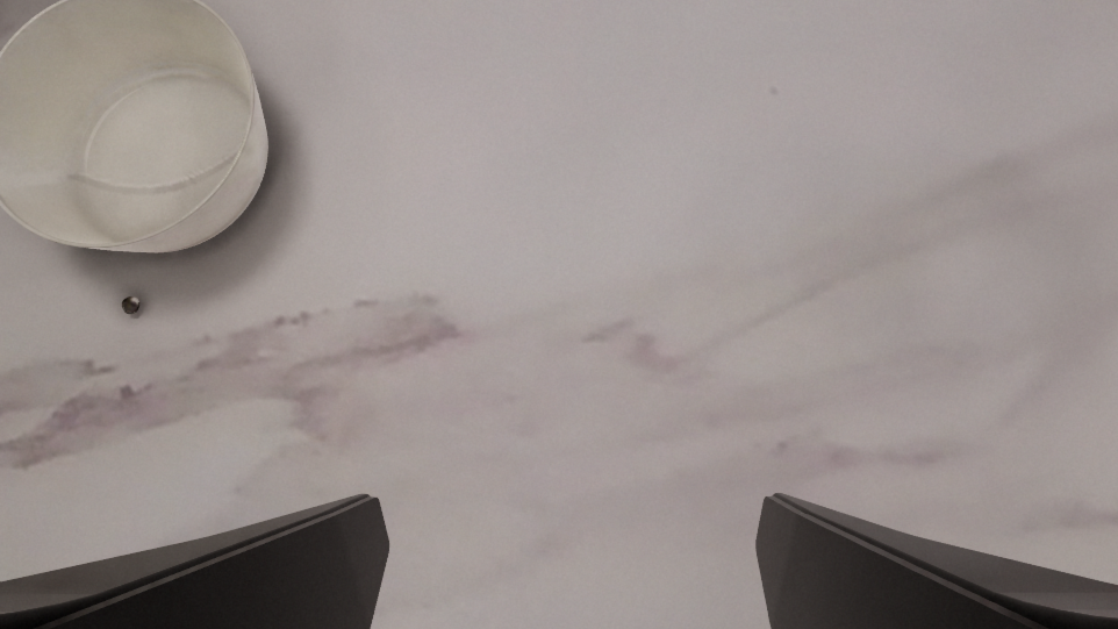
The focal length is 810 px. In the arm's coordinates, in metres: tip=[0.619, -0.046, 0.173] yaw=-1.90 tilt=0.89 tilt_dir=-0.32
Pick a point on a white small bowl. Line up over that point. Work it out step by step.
White small bowl: pixel (153, 129)
Where the gripper would land: (593, 524)
Error right in the picture ≈ -0.208 m
Error up in the picture ≈ 0.182 m
Picture right, in the arm's axes = (cos(yaw), sin(yaw)) = (cos(-1.90), sin(-1.90)) = (-0.323, -0.946)
Picture up, in the arm's axes = (-sin(yaw), cos(yaw)) = (0.946, -0.323)
Move = error right * picture right + error up * picture up = -0.208 * (-0.323, -0.946) + 0.182 * (0.946, -0.323) = (0.239, 0.138) m
New position = tip + move = (0.619, -0.046) + (0.239, 0.138) = (0.858, 0.092) m
Length of the move = sqrt(0.239^2 + 0.138^2) = 0.276 m
Lined up before moving (within 0.02 m)? 0.276 >= 0.02, so no
